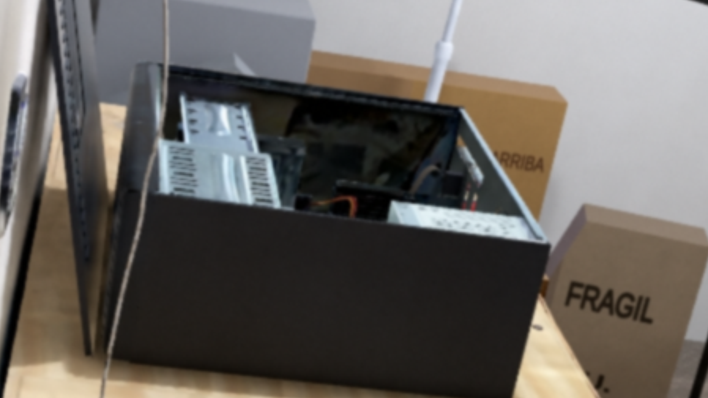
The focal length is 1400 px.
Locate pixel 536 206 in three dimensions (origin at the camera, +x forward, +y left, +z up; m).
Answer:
(3.549, -0.464, -0.018)

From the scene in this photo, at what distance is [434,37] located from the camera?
3.688m

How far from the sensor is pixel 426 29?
367.7 cm

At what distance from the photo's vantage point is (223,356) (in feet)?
4.414

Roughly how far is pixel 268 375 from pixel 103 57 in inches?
75.23

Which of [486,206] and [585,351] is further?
[585,351]

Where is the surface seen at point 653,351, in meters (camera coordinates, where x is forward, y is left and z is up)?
(3.492, -0.747, -0.379)

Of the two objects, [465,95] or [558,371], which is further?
[465,95]

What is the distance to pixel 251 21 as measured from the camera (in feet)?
10.350

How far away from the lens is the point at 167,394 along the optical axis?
1.298 meters

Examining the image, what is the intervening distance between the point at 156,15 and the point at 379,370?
74.82 inches

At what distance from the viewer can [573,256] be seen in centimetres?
342.8

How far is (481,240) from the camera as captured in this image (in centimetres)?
133.4

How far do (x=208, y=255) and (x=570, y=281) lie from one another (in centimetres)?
225.3

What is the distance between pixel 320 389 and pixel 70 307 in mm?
274

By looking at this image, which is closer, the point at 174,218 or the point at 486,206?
the point at 174,218

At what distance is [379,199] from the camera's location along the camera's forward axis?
166.8cm

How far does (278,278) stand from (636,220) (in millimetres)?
2280

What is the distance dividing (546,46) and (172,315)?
2562 mm

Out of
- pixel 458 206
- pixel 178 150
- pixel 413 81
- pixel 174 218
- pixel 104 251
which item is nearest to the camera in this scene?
pixel 174 218

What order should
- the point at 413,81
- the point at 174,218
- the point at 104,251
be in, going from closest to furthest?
the point at 174,218 → the point at 104,251 → the point at 413,81

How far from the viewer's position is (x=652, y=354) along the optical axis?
11.466ft

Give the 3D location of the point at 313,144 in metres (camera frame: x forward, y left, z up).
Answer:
(1.731, 0.051, 0.067)
